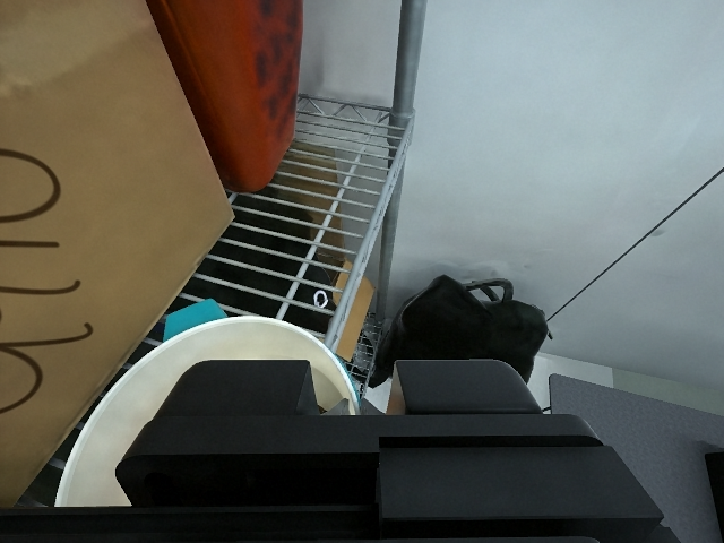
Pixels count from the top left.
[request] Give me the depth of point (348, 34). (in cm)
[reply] 40.6
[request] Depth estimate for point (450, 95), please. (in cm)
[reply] 43.8
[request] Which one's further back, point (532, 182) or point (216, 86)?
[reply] point (532, 182)
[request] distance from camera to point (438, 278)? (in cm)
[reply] 66.8
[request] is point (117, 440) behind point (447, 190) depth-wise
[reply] No.
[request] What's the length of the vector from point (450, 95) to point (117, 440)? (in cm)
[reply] 50.0
